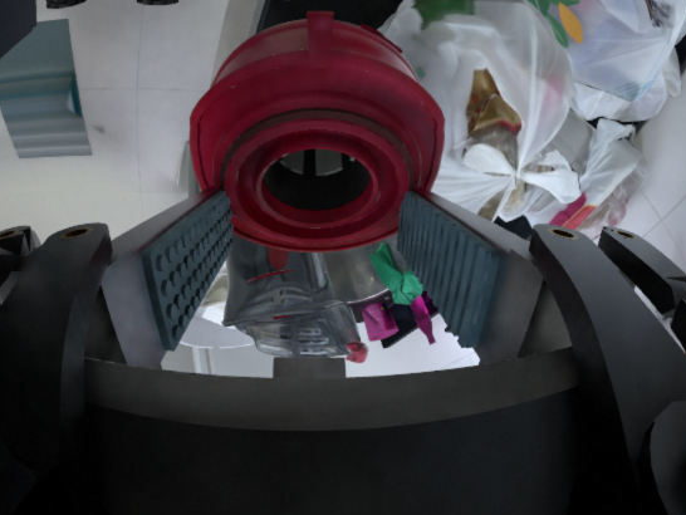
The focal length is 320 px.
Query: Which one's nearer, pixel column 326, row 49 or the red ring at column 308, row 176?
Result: pixel column 326, row 49
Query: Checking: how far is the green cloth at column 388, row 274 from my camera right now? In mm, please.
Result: approx. 845 millimetres
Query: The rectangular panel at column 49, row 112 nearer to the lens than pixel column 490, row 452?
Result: no
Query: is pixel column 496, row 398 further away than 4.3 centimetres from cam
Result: no
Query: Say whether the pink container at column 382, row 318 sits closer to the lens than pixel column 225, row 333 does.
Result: no
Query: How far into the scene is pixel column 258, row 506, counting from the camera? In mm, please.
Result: approx. 13 millimetres
